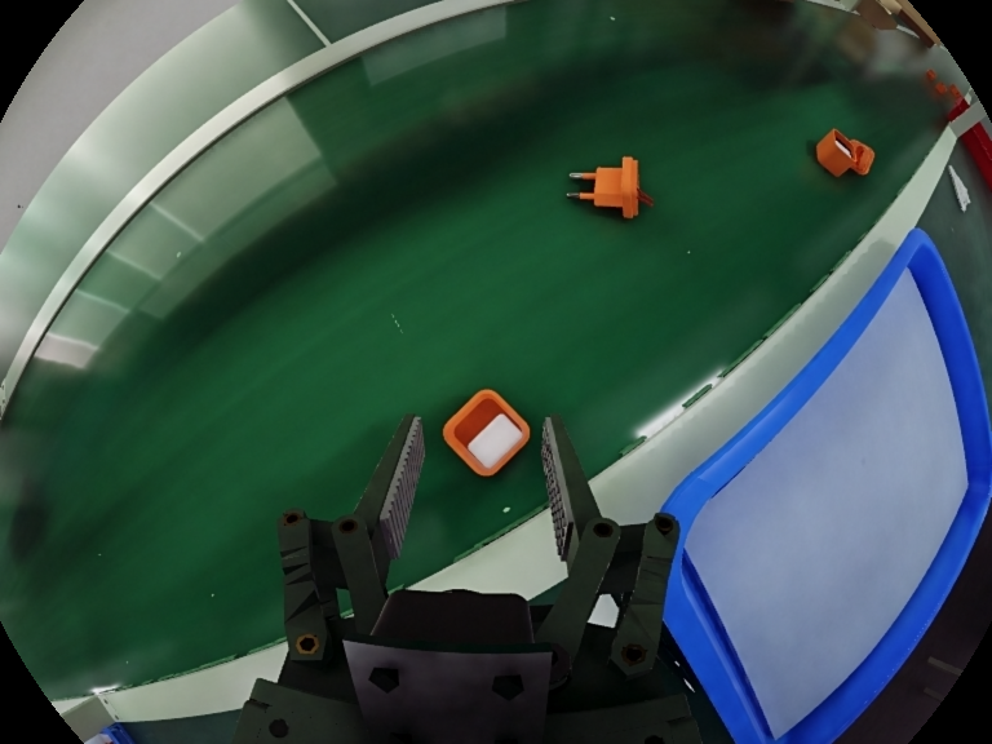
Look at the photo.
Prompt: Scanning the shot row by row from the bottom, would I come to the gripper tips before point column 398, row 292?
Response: Yes.

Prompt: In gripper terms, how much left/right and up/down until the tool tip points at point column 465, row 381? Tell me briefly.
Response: Jog 1.1 centimeters left and 0.9 centimeters up.

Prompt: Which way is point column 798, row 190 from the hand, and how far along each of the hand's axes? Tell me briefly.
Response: Travel 27.8 centimeters right, 15.2 centimeters up and 13.1 centimeters forward.

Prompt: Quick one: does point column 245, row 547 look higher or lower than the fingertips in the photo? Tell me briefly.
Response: Point column 245, row 547 is lower in the photo.

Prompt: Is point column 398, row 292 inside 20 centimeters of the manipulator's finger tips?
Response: yes

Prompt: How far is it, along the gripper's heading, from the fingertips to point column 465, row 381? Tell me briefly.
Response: About 4.0 centimeters.

